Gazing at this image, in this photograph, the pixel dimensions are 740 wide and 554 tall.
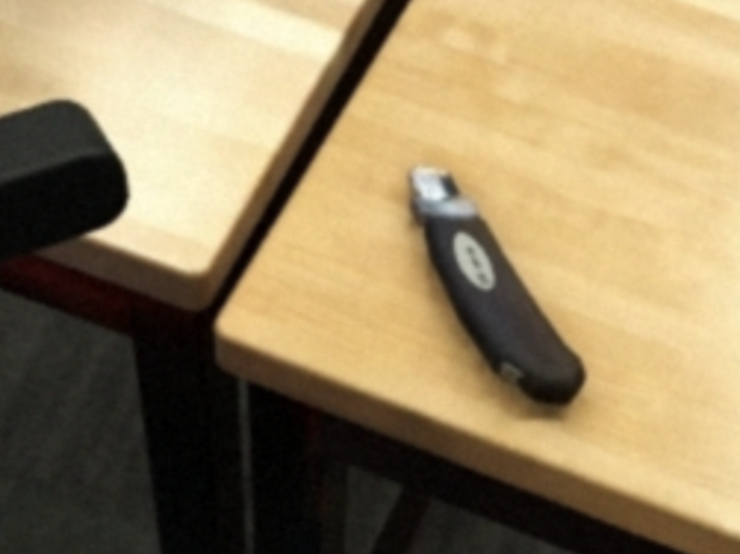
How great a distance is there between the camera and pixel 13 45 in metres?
1.099

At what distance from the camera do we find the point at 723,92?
110.0 centimetres

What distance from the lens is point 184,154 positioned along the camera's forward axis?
1.054 meters

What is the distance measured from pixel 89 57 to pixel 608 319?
35.7 cm

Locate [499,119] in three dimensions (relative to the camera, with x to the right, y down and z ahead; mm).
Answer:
(79, -96, 1080)

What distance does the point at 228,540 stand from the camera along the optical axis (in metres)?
1.326

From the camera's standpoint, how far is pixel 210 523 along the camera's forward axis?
4.170ft

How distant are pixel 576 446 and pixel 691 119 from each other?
251 mm

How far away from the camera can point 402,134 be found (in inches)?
42.12

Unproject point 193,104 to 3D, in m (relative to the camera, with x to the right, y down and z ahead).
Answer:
(-0.106, -0.103, 1.077)

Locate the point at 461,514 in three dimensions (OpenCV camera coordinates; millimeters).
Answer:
(105, 274, 2036)

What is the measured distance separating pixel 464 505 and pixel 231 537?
0.335 metres

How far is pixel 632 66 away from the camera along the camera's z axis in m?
1.110

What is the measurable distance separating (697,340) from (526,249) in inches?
4.43

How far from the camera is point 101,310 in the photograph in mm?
1113

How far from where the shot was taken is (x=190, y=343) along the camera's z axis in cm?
108.6

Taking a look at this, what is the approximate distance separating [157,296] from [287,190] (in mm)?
158
